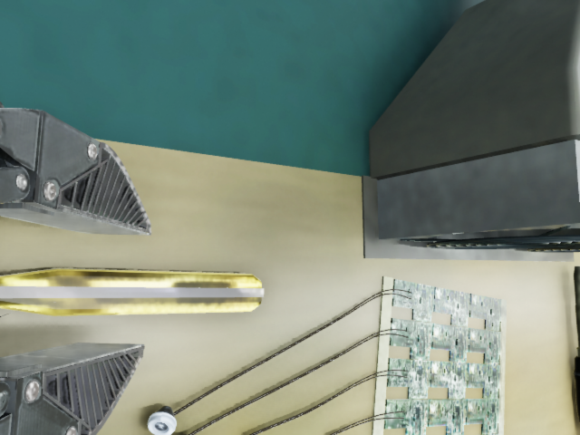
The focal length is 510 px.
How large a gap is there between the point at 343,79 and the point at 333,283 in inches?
5.10

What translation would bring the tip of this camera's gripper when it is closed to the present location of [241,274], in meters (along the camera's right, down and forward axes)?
(0.041, 0.001, 0.057)

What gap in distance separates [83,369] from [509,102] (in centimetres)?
22.2

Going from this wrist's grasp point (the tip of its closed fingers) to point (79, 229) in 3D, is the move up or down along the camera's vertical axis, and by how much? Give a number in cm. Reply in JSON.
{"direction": "up", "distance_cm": 2.3}

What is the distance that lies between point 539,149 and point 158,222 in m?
0.184

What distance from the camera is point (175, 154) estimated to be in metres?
0.248

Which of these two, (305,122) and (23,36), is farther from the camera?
(305,122)

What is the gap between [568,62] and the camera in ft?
0.767

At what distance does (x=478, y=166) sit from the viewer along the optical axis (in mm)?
271

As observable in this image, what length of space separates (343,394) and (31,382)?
0.679ft

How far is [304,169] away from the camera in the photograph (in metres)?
0.296

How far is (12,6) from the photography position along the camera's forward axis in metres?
0.213

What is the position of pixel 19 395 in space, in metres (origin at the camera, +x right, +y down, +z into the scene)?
(-0.064, 0.042, 0.121)

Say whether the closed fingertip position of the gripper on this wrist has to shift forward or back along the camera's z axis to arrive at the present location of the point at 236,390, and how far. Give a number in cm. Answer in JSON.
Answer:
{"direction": "forward", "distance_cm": 6.1}

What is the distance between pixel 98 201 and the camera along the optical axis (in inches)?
6.21

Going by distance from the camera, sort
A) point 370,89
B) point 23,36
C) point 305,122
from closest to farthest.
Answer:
point 23,36
point 305,122
point 370,89

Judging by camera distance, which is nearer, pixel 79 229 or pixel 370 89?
pixel 79 229

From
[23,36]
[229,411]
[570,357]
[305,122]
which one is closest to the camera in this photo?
[23,36]

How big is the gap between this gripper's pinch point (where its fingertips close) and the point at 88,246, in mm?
36

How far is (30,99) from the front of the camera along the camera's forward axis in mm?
214

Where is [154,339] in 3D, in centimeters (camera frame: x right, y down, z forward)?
(-6.2, 5.6, 23.3)

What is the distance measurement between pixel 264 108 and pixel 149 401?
0.162 m

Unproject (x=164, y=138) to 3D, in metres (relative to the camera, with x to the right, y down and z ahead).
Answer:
(-0.061, -0.039, 0.249)

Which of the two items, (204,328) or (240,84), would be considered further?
(240,84)

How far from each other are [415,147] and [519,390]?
0.236 meters

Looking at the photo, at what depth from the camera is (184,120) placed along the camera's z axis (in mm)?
256

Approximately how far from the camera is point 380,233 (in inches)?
12.75
